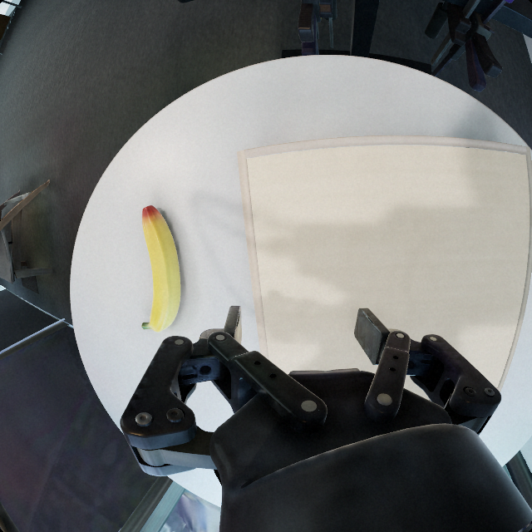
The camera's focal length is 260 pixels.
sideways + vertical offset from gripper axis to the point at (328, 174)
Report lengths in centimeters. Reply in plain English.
In the end effector's frame, pointing the fingers straight at the point at (328, 174) calls for a shift of 3.3 cm right and 9.7 cm up.
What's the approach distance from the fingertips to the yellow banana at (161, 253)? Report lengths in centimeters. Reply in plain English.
13.0 cm or so.
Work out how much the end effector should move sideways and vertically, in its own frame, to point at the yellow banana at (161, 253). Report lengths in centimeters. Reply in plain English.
Move the gripper 14.2 cm left and 1.6 cm up.
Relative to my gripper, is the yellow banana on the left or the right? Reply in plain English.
Going by the photo, left.
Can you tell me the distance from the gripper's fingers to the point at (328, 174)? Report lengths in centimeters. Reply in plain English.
Distance is 11.8 cm.
